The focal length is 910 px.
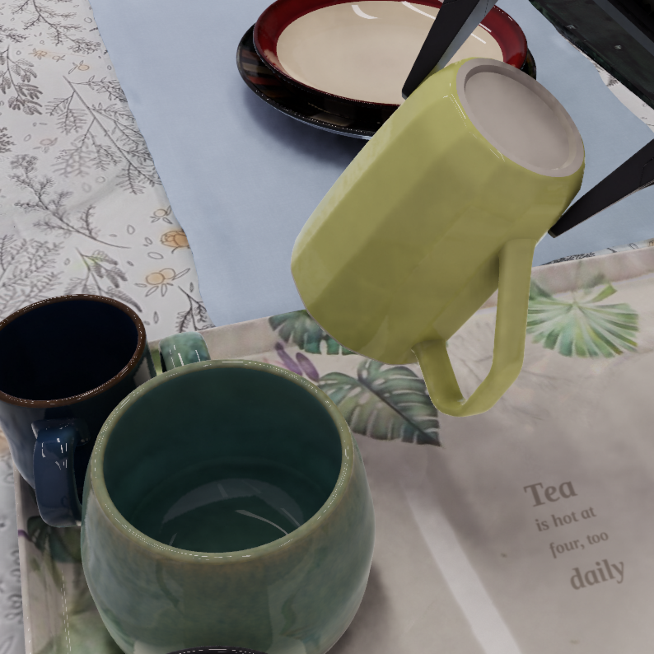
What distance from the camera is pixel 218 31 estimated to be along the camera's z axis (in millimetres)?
766

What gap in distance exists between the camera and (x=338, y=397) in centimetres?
46.0

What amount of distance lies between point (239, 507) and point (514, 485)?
12.8 centimetres

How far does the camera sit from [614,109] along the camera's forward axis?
0.69 m

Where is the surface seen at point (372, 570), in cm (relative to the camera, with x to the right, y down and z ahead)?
(2.0, 10.4, 38.7)

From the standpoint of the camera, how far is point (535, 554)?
0.39 metres

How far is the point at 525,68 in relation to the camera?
67.8cm

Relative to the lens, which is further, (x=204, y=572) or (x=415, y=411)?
(x=415, y=411)

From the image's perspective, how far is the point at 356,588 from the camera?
331 millimetres

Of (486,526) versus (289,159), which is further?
(289,159)

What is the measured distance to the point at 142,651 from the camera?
322 mm

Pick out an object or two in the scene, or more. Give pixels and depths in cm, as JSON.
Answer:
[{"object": "light green mug", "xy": [380, 289], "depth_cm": 35.4}, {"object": "teal green mug", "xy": [229, 419], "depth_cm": 38.7}]

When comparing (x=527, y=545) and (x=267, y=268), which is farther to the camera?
(x=267, y=268)

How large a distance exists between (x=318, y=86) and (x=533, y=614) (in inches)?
16.53

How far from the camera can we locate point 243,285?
1.727 feet

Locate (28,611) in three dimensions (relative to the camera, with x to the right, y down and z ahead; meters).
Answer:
(-0.115, 0.110, 0.358)

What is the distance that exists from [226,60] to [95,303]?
39.4 cm

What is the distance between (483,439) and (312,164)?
0.26m
